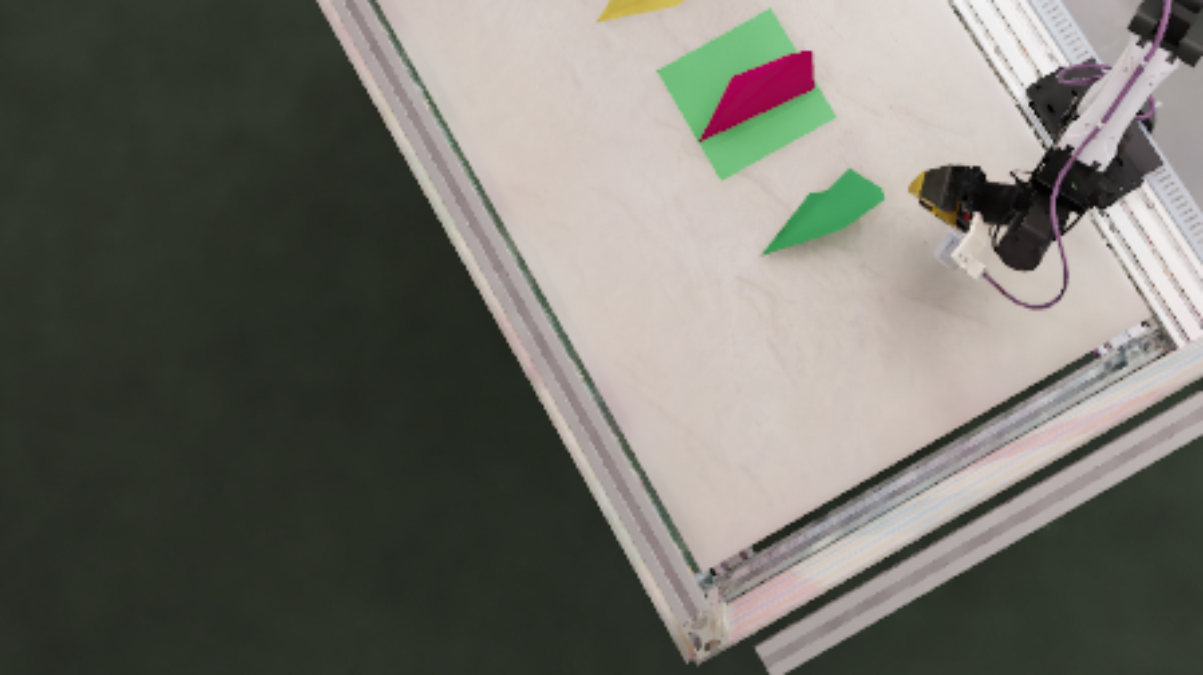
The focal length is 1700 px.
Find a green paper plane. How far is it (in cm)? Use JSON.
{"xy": [853, 186], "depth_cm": 237.7}
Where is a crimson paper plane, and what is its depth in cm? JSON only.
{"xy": [738, 97], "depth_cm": 239.3}
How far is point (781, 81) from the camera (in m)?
2.400
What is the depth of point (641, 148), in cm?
245.9
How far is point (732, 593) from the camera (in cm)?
237.8
